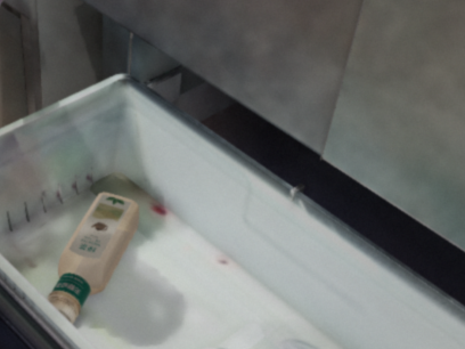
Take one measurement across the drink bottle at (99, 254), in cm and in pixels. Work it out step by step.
Physical size ≈ 6.8 cm
Opposite edges: (70, 239), (117, 264)
Apparent size = √((117 - 70)² + (264 - 239)²) = 53 px
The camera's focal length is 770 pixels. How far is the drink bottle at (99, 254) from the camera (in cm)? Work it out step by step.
Depth = focal length · physical size / apparent size = 770 · 6.8 / 53 = 98.8 cm
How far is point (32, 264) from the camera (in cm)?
99.0
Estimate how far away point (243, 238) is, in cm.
98.0
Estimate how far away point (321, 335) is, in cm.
93.0
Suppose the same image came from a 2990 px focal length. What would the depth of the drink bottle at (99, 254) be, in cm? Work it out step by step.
Depth = focal length · physical size / apparent size = 2990 · 6.8 / 53 = 383.6 cm
